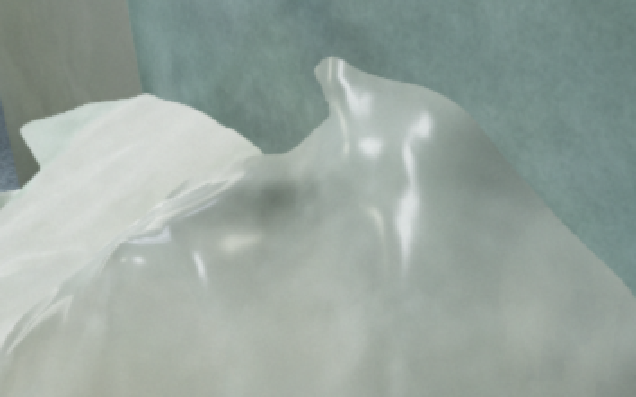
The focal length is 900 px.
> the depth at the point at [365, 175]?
~8 inches.
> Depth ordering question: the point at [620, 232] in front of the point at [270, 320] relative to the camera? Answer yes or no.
No.
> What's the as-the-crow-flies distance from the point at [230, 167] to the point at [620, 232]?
~5 inches.
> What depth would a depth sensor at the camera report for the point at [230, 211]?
~9 inches.
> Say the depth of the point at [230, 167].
~10 inches.
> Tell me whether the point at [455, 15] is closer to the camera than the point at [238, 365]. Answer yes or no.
No.
